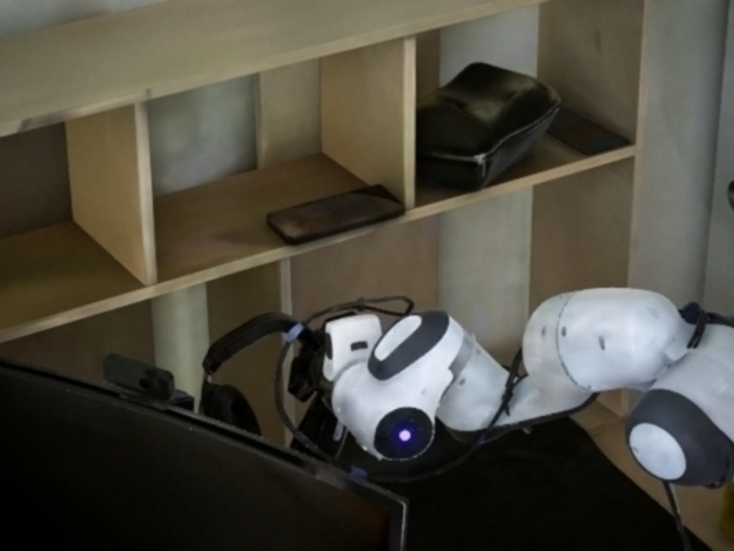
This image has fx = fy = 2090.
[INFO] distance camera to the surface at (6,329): 2.59 m
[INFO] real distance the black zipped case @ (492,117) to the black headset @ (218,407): 0.57 m
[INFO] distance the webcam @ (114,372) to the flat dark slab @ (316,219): 0.55 m
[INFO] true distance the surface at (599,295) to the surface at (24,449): 0.72 m
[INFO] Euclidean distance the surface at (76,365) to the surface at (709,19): 1.21 m
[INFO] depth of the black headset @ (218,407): 2.65 m
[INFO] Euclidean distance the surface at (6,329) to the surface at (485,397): 0.61 m
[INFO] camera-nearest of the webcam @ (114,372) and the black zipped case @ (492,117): The webcam
